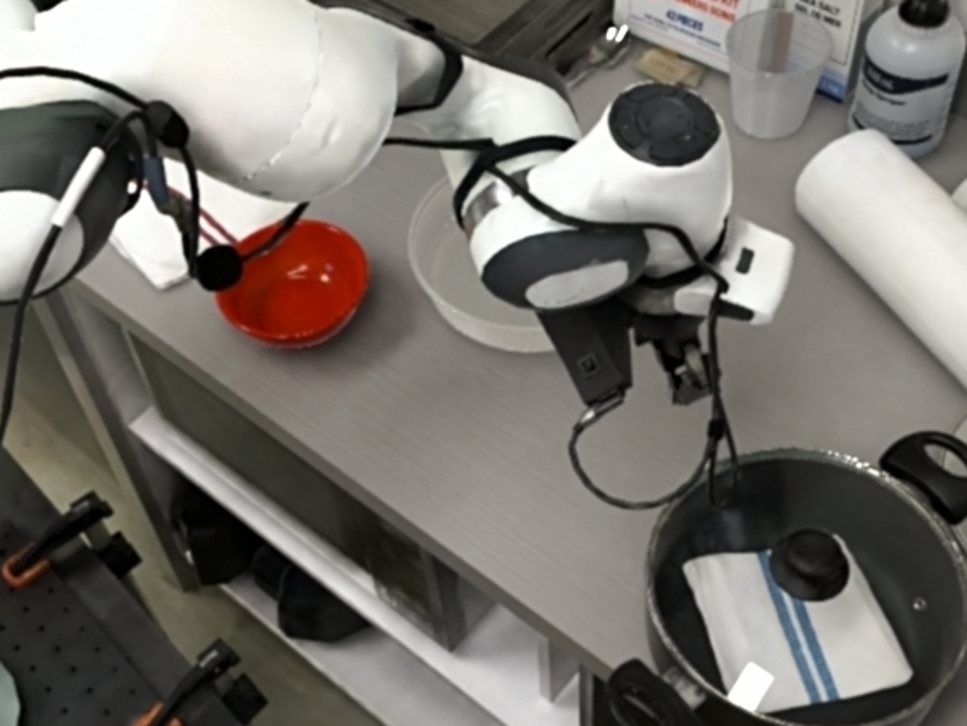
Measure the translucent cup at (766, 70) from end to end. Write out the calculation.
Actual size: about 14.3 cm
Edges: (742, 131), (792, 10)
Apparent size = sqrt((792 - 742)^2 + (131 - 10)^2) = 131 px
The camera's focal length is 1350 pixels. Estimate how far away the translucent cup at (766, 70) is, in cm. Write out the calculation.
Distance = focal length * actual size / apparent size = 1350 * 14.3 / 131 = 147.4 cm
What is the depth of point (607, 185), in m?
0.847
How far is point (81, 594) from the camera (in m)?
1.191
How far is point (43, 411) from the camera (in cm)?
231.8
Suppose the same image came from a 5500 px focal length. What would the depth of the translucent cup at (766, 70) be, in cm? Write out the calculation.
Distance = focal length * actual size / apparent size = 5500 * 14.3 / 131 = 600.4 cm
